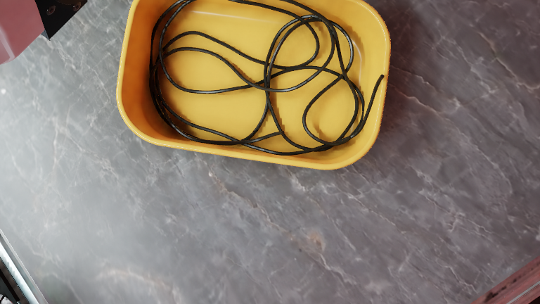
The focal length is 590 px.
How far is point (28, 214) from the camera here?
0.60 meters

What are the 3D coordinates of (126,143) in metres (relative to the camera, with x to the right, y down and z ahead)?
(-0.147, -0.008, 0.605)

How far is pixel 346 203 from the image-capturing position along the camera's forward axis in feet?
1.97

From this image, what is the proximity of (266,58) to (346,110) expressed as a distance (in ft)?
0.32

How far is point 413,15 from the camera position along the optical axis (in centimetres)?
61.1

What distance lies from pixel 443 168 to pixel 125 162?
1.059ft

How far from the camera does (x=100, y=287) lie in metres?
0.60

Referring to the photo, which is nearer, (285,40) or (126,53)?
(126,53)

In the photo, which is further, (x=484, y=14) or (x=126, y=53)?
(x=484, y=14)

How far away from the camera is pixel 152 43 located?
60.1cm

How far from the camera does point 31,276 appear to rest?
59.8cm

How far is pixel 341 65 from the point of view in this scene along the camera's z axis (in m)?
0.58

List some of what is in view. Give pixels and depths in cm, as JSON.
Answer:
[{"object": "black cable", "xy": [319, 17], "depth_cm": 56.7}]

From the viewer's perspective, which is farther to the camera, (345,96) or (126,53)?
(345,96)

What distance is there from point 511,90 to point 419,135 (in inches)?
4.14

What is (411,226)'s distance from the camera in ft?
1.96

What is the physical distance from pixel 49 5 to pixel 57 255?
1.399 ft

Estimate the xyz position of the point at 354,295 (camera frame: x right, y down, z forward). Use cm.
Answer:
(8.5, 14.4, 59.4)
